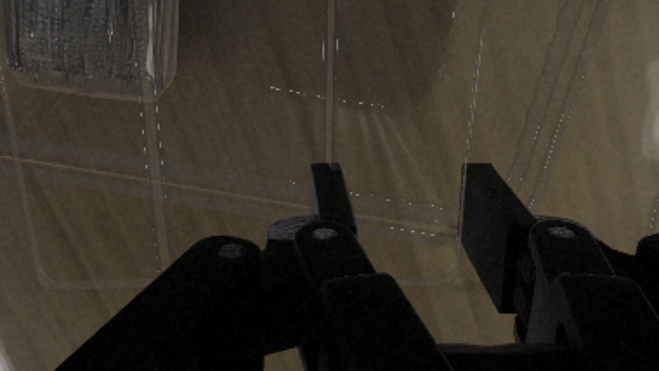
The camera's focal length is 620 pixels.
Find the depth of point [633, 319]. The camera is 0.094 metres from point [633, 319].
I need to know: is point [493, 366] over 0.16 metres from the camera? nope
Point [633, 319] from point [479, 201], distance? 0.061 metres or so.
please estimate depth for point [247, 323] Roughly 0.119 metres.
Depth check: which is nearer the camera, point [614, 267] or point [593, 321]? Point [593, 321], by the look of it.
Distance of point [479, 201] from the lens? Around 0.152 metres.
How far does point [347, 318] lie from the point of view of this shot? Roughly 0.091 metres.
Point [247, 323] is how far from point [347, 318]? I get 0.034 metres.
